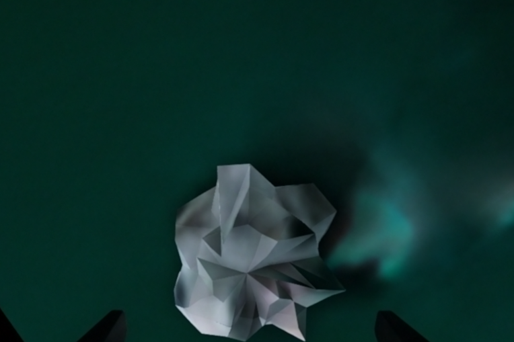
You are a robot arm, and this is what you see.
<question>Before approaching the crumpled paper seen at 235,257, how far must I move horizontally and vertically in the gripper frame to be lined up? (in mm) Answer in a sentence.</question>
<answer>Move the gripper 6 mm to the left and 11 mm up.</answer>
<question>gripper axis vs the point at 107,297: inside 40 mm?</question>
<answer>No.</answer>
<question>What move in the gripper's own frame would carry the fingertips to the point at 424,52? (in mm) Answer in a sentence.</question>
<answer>It's 101 mm to the right, 93 mm up and 92 mm forward.</answer>
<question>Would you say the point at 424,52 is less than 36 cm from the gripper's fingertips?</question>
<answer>Yes.</answer>
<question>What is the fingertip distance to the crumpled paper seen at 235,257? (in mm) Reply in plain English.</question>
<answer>Straight-line range from the fingertips to the crumpled paper seen at 235,257: 24 mm.</answer>
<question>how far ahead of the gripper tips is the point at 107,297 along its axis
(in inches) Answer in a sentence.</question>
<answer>For the fingertips to be even with the point at 107,297, the arm must advance 2.0 in.</answer>
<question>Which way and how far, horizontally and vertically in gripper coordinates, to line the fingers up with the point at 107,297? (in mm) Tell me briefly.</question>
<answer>It's 78 mm to the left and 39 mm down.</answer>
